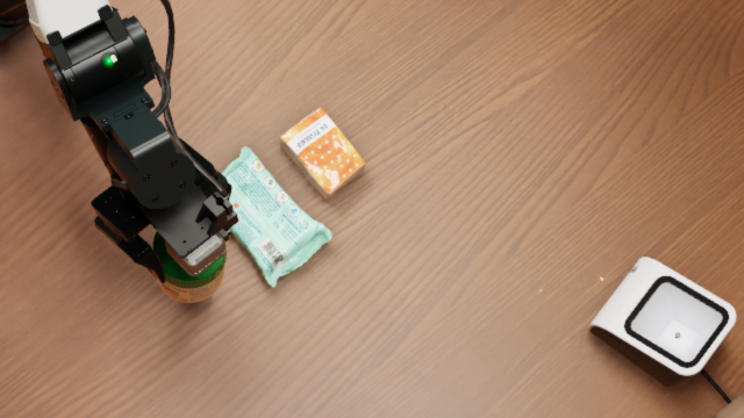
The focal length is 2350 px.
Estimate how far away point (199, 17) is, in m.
2.34
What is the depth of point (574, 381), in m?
2.27
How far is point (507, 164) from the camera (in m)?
2.32
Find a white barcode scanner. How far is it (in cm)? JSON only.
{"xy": [648, 316], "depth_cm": 222.2}
